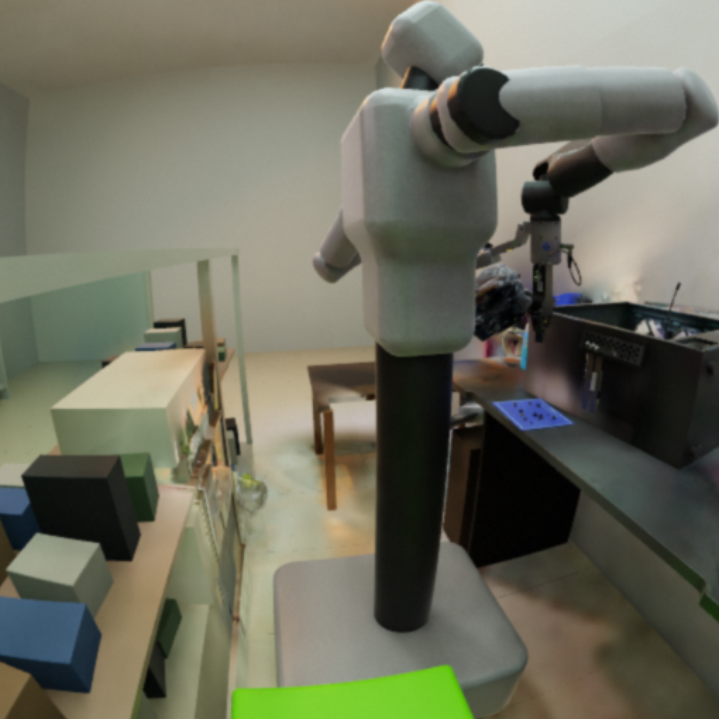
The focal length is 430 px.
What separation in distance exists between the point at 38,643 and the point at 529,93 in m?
0.779

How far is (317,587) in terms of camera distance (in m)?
0.954

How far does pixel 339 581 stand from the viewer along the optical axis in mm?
975

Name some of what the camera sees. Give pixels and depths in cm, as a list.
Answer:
- black computer case (673,422): 53.4 cm
- blue mat (509,405): 83.6 cm

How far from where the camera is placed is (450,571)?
99.4 centimetres

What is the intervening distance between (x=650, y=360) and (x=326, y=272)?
0.738 meters

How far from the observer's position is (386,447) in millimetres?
706

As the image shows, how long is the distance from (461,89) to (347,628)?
985mm

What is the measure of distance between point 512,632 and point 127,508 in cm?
80.6

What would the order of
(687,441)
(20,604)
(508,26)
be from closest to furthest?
1. (20,604)
2. (687,441)
3. (508,26)

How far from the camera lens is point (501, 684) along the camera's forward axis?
0.679 metres

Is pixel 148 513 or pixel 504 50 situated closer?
pixel 148 513

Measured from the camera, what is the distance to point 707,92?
1.078ft

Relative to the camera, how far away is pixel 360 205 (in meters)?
0.560

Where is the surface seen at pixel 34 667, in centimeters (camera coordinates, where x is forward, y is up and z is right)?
(27.6, -33.5, -32.9)

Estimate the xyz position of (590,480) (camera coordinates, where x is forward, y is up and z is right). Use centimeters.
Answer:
(54.3, -17.7, 33.0)

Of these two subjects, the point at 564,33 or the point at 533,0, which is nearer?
the point at 564,33

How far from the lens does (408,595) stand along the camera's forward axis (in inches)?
30.47
